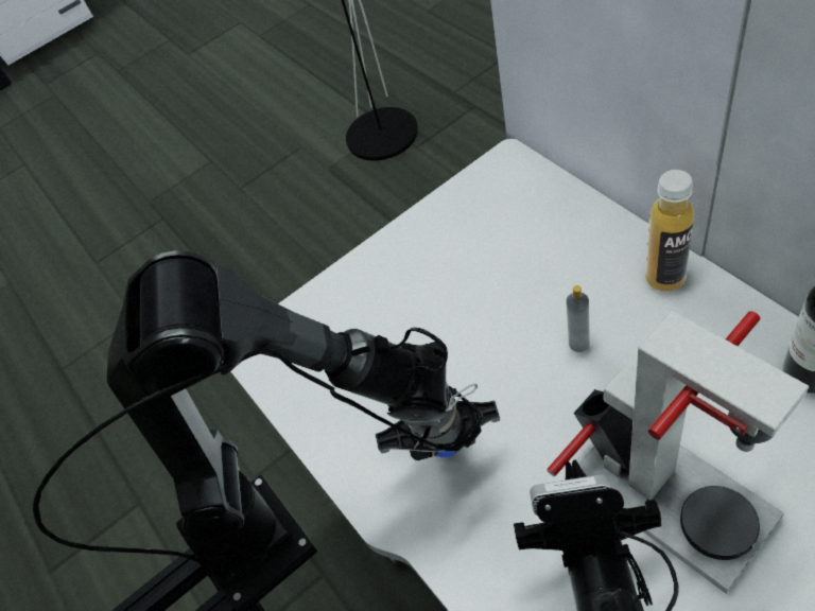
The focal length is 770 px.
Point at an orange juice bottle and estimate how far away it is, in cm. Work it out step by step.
Pixel: (671, 251)
Edges: (648, 238), (690, 244)
Apparent size = √((690 − 648)² + (244 − 238)²) = 42 px
Physical size ≈ 5.2 cm
Depth = focal length × physical size / apparent size = 770 × 5.2 / 42 = 95.3 cm
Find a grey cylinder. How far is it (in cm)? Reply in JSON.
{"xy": [575, 330], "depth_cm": 98.7}
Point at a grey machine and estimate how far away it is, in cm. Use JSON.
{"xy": [674, 360], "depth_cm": 64.7}
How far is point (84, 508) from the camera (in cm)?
191.2
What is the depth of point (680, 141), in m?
0.965
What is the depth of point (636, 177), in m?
1.088
